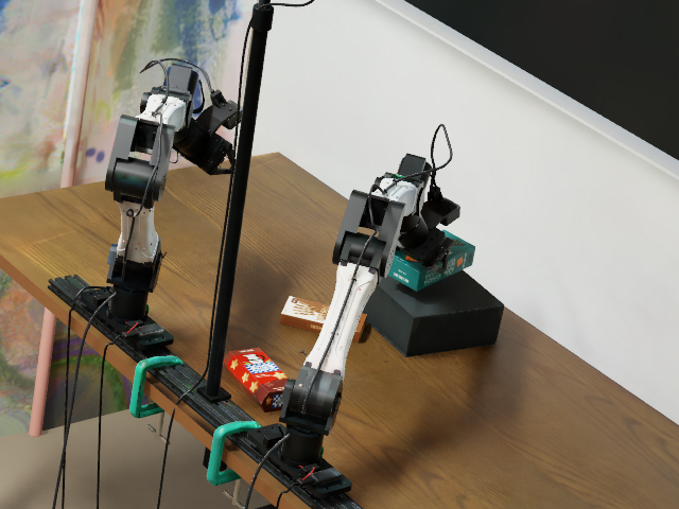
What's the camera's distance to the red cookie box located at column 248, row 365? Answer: 3.92 m.
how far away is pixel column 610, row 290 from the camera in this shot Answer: 4.25 m.
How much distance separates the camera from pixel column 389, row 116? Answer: 4.67 m.
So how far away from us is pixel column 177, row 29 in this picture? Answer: 4.83 m.
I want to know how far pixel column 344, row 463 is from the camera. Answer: 3.76 m.
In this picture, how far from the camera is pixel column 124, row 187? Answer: 3.72 m.
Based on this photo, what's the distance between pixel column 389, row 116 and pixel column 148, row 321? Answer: 0.90 m.
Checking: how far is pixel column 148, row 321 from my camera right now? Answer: 3.99 m.
